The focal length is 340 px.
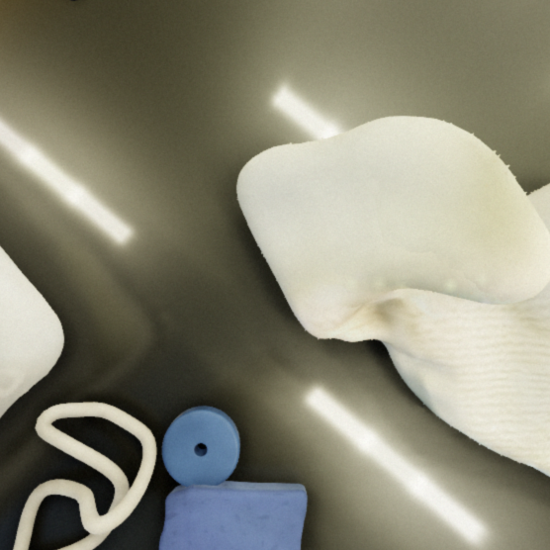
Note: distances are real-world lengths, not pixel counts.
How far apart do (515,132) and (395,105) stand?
2.72 inches

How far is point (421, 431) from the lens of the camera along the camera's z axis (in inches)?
6.94

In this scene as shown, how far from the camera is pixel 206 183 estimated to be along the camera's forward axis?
187mm

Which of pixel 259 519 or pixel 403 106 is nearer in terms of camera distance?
pixel 259 519

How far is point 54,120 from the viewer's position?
0.606ft

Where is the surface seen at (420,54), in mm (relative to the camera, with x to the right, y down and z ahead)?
(81, -124, 212)

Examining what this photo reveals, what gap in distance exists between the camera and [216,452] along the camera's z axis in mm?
154

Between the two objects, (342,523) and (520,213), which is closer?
(520,213)

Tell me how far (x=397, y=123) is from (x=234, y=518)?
0.167m

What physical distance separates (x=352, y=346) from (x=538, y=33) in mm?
212

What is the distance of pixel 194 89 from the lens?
195mm

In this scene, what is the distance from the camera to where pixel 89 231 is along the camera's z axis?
0.579ft

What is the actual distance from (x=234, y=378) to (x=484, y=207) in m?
0.127

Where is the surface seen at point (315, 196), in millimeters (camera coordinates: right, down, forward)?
(14, -28, 131)

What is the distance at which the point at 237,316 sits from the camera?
17.7 centimetres

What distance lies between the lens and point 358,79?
206 mm

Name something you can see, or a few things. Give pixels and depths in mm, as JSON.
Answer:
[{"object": "blue disc", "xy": [184, 429], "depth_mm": 154}, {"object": "white towel", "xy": [466, 335], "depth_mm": 140}]

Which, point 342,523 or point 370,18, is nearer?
point 342,523
